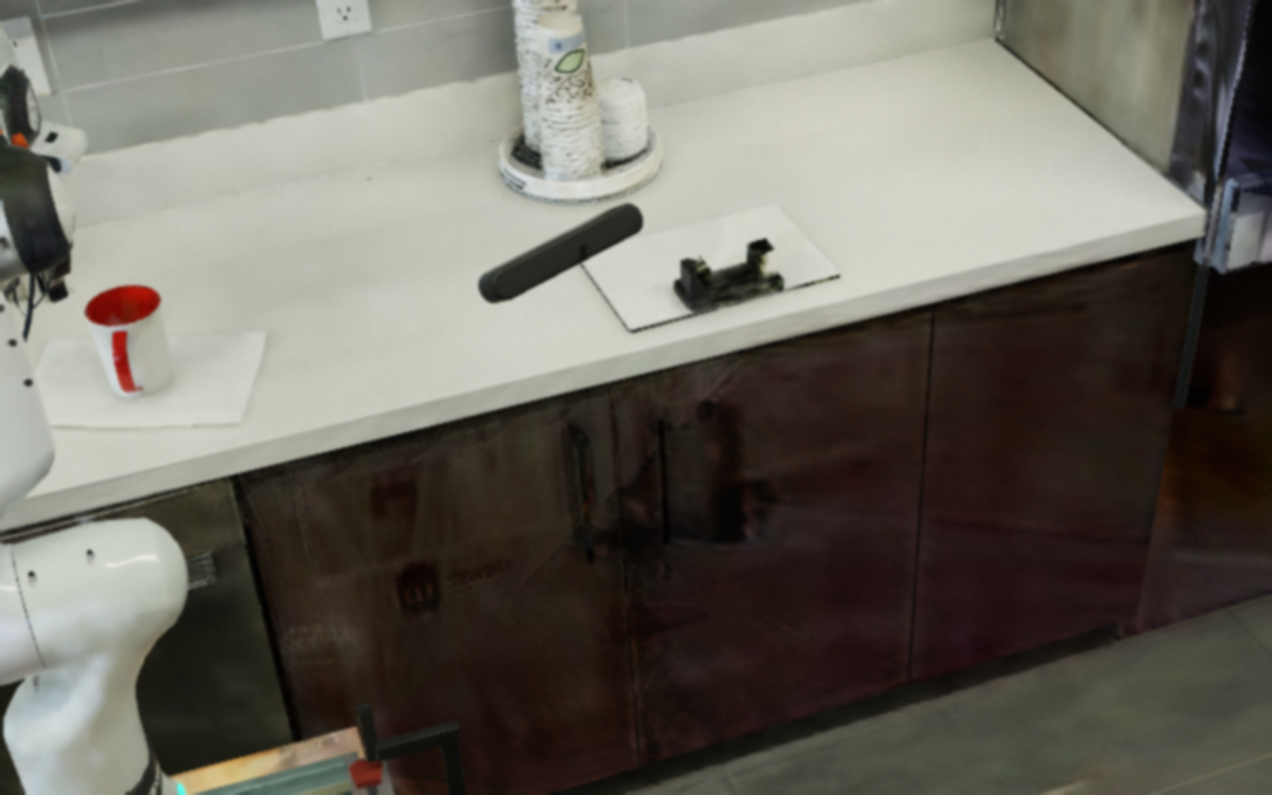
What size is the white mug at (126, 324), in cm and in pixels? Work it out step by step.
Physical size ~ 13.6 cm
Edge pixels: (117, 286), (145, 395)
Size in the image = sqrt((145 - 117)**2 + (395 - 286)**2) = 113 px
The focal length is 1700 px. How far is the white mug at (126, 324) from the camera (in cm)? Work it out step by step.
Depth = focal length * physical size / size in the image = 1700 * 13.6 / 113 = 204.6 cm
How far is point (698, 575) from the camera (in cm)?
237.4
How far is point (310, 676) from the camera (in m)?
2.24
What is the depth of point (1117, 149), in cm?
243.1
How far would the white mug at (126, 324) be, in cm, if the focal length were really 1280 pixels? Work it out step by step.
Depth = focal length * physical size / size in the image = 1280 * 13.6 / 113 = 154.1 cm
